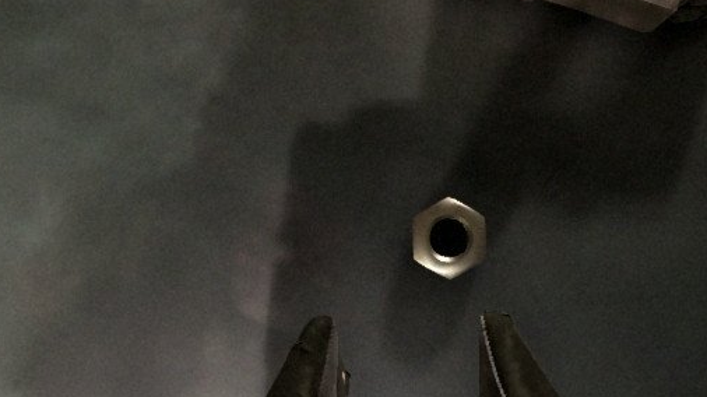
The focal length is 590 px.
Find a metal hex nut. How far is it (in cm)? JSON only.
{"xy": [428, 221], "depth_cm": 12.3}
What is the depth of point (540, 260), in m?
0.129
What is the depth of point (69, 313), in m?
0.133
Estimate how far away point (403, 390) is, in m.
0.128
